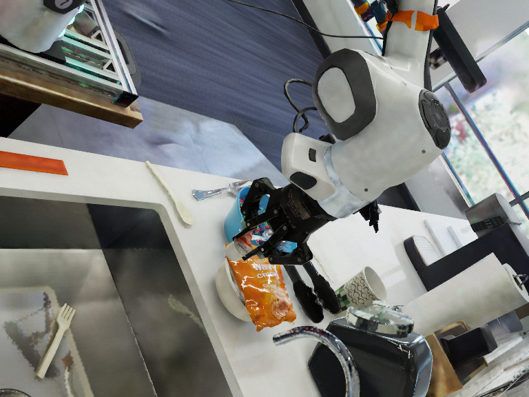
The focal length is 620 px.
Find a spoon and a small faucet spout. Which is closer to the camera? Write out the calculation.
Spoon: at (186, 219), depth ≈ 112.9 cm
Small faucet spout: at (328, 339), depth ≈ 83.0 cm
Depths: 83.0 < 112.9
Answer: small faucet spout
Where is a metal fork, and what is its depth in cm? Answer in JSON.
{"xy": [199, 193], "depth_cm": 121.2}
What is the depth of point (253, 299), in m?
1.019
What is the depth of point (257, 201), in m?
0.901
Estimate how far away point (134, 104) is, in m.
1.267
